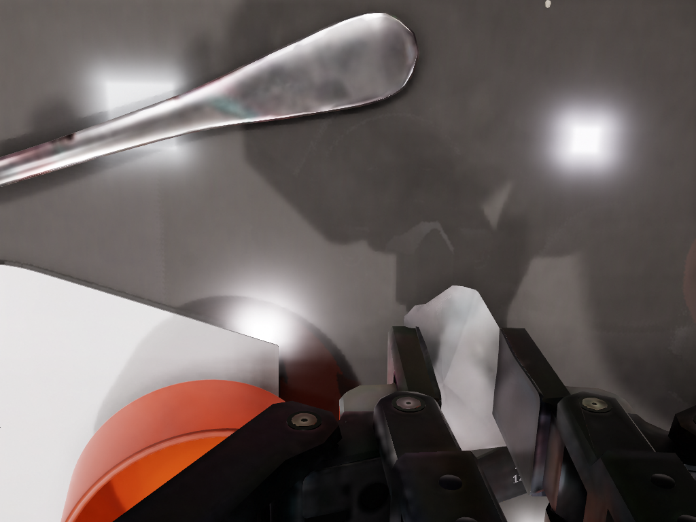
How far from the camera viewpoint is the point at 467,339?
16.5 cm

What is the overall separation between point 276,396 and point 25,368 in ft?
0.23

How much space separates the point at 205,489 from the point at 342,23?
0.389ft

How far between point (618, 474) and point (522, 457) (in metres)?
0.05

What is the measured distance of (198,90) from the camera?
178mm

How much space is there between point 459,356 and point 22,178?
0.379ft

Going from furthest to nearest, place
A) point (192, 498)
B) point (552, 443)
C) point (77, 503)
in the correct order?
1. point (77, 503)
2. point (552, 443)
3. point (192, 498)

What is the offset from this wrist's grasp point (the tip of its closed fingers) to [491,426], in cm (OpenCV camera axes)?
(0.9, 1.5, 0.2)

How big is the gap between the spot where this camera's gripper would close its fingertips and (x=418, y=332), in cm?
1.6

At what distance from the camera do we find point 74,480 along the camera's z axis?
178 mm

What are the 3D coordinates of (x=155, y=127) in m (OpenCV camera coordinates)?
(-0.048, -0.033, 0.178)

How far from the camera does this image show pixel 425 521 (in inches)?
3.45

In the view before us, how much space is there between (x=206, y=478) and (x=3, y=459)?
5.38 inches

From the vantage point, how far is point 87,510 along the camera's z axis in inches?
7.68

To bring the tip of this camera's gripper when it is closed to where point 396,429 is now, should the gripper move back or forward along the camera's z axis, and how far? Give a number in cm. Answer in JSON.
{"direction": "back", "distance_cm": 5.6}

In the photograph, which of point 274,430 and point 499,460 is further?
point 499,460

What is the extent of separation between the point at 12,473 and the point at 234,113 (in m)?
0.13

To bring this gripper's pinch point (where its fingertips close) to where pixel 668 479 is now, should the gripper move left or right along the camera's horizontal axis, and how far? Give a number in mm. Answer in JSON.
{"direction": "right", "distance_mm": 17}

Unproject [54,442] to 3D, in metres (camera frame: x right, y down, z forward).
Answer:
(-0.085, 0.053, 0.208)

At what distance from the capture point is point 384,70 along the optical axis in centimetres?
17.7

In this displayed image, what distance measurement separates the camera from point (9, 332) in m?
0.20

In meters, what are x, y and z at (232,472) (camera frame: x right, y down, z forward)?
(-0.017, 0.031, 0.104)

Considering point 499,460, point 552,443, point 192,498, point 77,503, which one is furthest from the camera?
point 499,460

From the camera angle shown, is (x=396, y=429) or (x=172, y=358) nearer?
(x=396, y=429)

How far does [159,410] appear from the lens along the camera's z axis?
0.18 meters

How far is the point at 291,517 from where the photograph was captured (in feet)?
0.39

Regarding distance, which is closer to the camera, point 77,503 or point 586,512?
point 586,512
